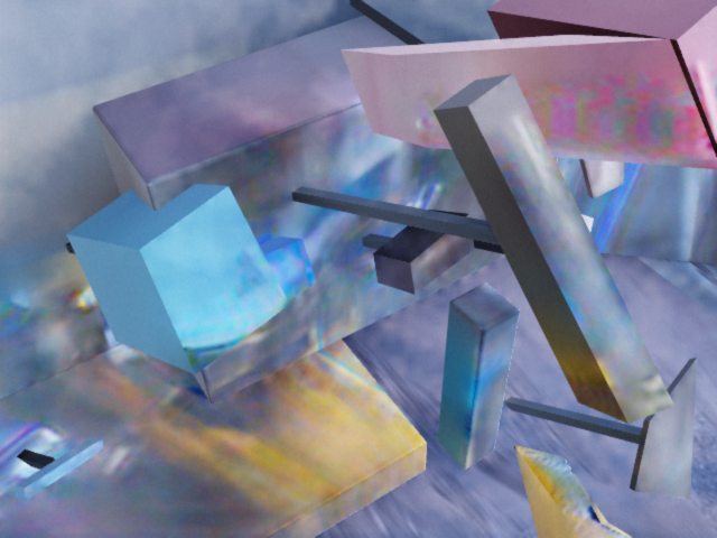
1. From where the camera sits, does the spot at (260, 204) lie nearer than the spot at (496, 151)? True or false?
false
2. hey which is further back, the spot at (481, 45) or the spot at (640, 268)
the spot at (640, 268)
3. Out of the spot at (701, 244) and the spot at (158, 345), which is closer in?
the spot at (158, 345)
